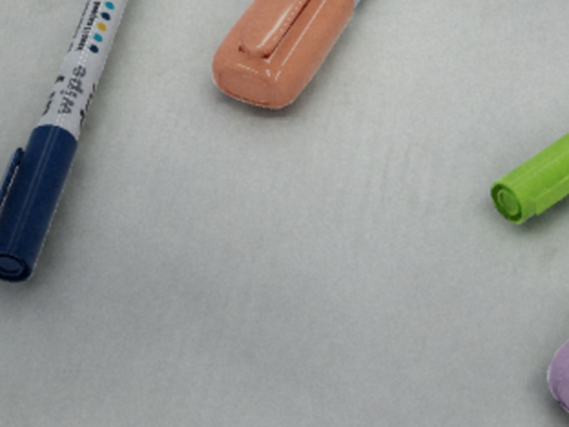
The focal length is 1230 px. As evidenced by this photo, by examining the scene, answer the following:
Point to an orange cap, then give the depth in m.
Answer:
[278, 70], 0.325 m

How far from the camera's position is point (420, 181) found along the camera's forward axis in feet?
1.044

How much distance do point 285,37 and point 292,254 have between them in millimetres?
64

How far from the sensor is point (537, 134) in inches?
12.91

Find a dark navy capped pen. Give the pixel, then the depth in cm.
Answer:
(86,68), 33.6 cm

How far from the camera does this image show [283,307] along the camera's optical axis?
0.294 meters

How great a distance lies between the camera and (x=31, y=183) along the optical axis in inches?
12.03

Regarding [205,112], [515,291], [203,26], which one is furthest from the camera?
[203,26]

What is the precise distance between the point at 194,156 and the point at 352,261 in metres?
0.055

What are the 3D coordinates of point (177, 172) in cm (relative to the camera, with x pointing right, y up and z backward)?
(-2.8, 1.1, -32.4)

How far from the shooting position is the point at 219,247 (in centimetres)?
30.7

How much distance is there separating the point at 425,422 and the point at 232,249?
6.7cm

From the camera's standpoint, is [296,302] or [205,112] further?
[205,112]

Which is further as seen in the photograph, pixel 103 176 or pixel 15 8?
pixel 15 8

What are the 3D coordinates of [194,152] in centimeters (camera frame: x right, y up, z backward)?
(-2.4, 1.6, -32.8)

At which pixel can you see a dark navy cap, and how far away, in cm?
[59,148], 31.5 cm

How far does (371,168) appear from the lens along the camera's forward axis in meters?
0.322

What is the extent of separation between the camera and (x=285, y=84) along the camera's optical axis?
0.325m

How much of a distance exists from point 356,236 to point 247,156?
40 mm

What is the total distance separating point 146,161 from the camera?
0.327m
